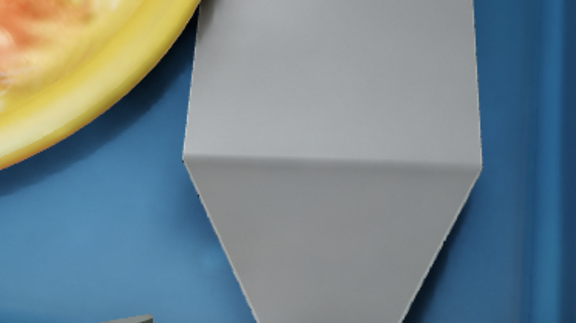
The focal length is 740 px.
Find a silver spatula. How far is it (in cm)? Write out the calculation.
Location: (362, 101)
Opposite edges: (182, 159), (481, 159)
Size in pixels = 481 - 182 = 299 px
Physical size ≈ 7.6 cm
Distance from the camera = focal length * physical size / size in pixels = 740 * 7.6 / 299 = 18.8 cm
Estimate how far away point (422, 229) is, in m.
0.172
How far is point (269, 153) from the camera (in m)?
0.190
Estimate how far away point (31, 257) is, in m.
0.179
